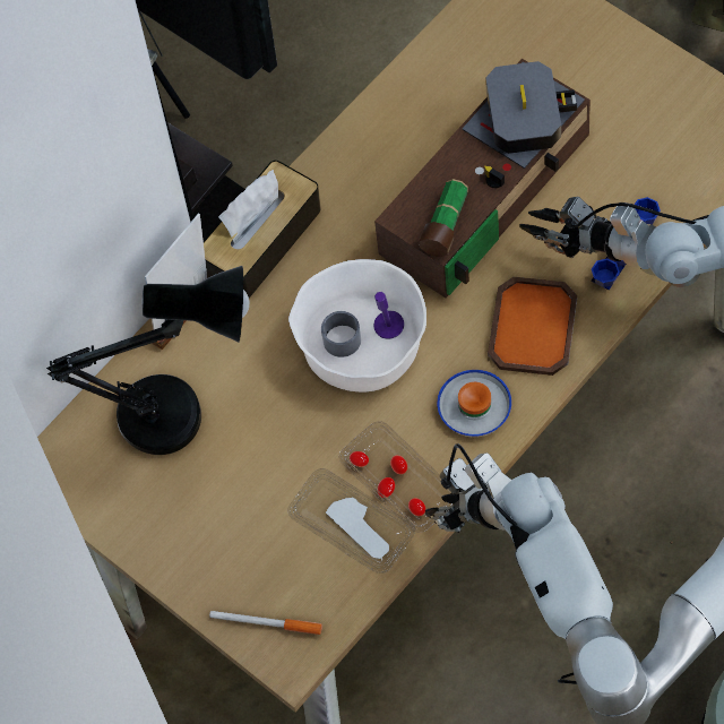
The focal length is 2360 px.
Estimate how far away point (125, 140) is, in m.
3.696
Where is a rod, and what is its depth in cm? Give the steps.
Position in the image: (290, 626)
Edge pixels: (210, 613), (321, 629)
Size in the image = sqrt((321 - 210)^2 + (629 - 613)^2) = 112 px
True size ≈ 18.5 cm
Depth = focal length * true size / size in the image = 2360 * 18.5 / 112 = 389.8 cm
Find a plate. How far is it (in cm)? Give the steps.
Position in the image: (447, 404)
Edge pixels: (449, 427), (499, 377)
Size in the image = sqrt((499 - 449)^2 + (427 - 377)^2) = 71 px
True size ≈ 12.1 cm
Depth = focal length * true size / size in the image = 2360 * 12.1 / 71 = 402.2 cm
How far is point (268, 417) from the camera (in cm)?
402.1
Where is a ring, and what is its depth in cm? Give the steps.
Position in the image: (341, 319)
Edge pixels: (341, 311), (341, 357)
Size in the image = 357 - 311 = 46 px
True size ≈ 7.9 cm
Depth = focal length * true size / size in the image = 2360 * 7.9 / 46 = 405.3 cm
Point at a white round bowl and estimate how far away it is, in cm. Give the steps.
Position in the image: (358, 293)
Edge pixels: (331, 266), (394, 382)
Size in the image = sqrt((394 - 331)^2 + (382 - 266)^2) = 132 px
True size ≈ 22.8 cm
Depth = focal length * true size / size in the image = 2360 * 22.8 / 132 = 407.6 cm
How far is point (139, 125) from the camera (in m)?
3.706
